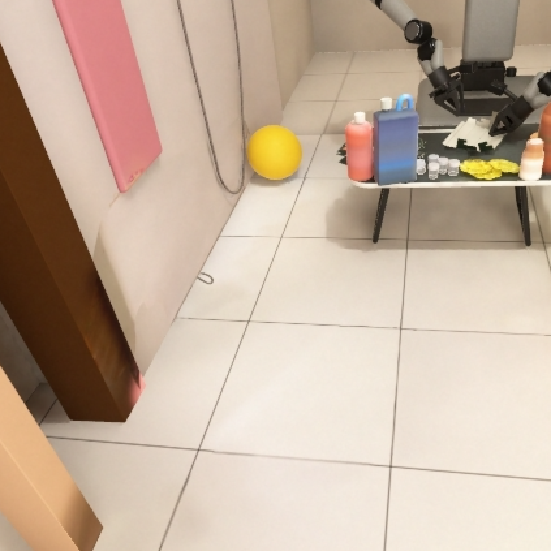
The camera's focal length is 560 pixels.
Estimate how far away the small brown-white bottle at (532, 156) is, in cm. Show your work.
True size ≈ 9.6 cm
Edges: (529, 180), (534, 143)
Size in pixels = √((534 - 529)² + (180 - 143)²) = 37 px
Depth = focal length × true size / size in pixels = 560 × 9.6 / 37 = 145.3 cm
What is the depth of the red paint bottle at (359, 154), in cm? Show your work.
True size ≈ 15.2 cm
Edges: (358, 123), (361, 181)
Size in pixels = √((361 - 358)² + (181 - 123)²) = 58 px
Depth = focal length × true size / size in pixels = 560 × 15.2 / 58 = 146.8 cm
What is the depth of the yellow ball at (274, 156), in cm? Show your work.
True size ≈ 19.0 cm
Edges: (274, 125), (274, 179)
Size in pixels = 179 - 125 = 54 px
Depth = focal length × true size / size in pixels = 560 × 19.0 / 54 = 197.0 cm
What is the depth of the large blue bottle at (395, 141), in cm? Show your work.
True size ≈ 20.4 cm
Edges: (395, 102), (395, 183)
Size in pixels = 183 - 102 = 81 px
Depth = focal length × true size / size in pixels = 560 × 20.4 / 81 = 141.0 cm
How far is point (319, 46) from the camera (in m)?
3.30
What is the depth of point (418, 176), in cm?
149.8
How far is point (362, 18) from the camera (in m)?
3.17
